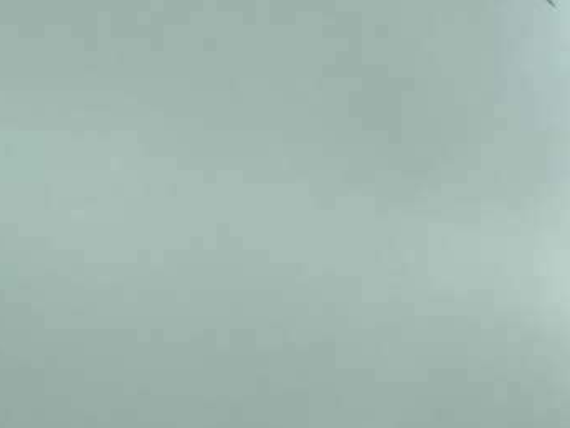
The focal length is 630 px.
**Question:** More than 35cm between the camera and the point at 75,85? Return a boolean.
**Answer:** false

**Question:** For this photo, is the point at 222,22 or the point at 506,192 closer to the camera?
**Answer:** the point at 222,22

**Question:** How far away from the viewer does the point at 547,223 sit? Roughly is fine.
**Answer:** 44cm

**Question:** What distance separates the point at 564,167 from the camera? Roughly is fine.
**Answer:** 48cm

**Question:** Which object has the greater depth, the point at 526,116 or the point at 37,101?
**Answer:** the point at 526,116

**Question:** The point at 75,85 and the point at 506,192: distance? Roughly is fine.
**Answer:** 29cm

